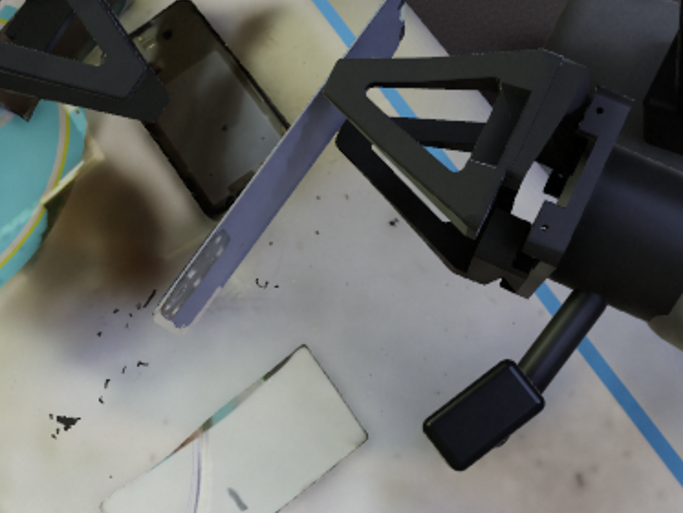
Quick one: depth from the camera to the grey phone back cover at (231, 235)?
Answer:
The camera is 440mm from the grey phone back cover at (231, 235).
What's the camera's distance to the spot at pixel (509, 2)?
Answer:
Roughly 1603mm.
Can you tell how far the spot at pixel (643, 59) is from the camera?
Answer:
1295mm, roughly.
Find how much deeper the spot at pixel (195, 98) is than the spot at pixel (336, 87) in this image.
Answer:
The spot at pixel (195, 98) is 348mm farther back.
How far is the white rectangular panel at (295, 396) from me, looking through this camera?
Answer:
It's roughly 669mm from the lens.
